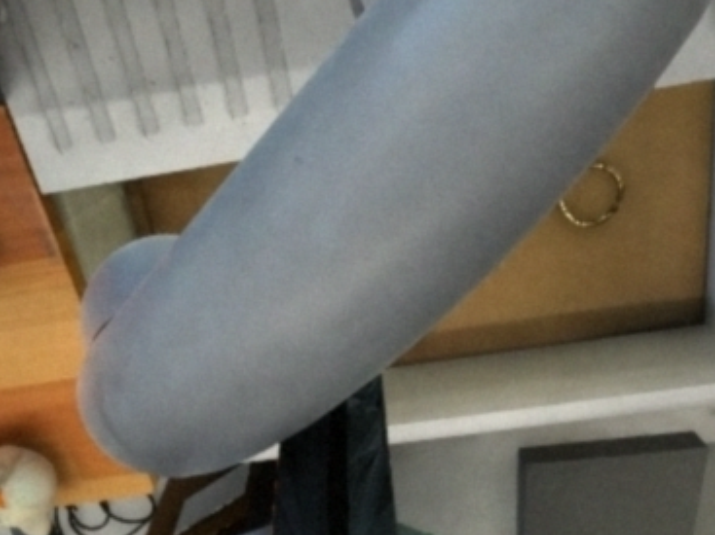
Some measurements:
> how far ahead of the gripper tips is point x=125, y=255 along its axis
Around 3.9 centimeters
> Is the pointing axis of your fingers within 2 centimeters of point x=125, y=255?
No
